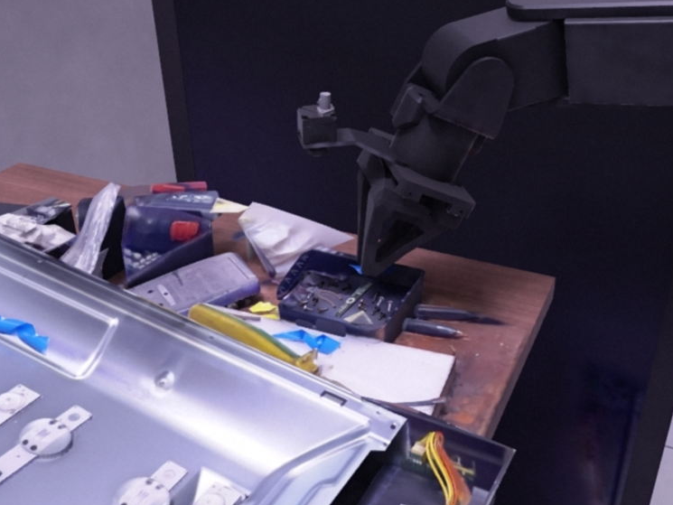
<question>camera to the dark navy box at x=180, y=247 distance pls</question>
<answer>around 699 mm</answer>
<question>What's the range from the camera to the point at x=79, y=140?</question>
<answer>around 1359 mm</answer>
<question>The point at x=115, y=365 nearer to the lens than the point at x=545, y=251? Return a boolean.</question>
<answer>true</answer>
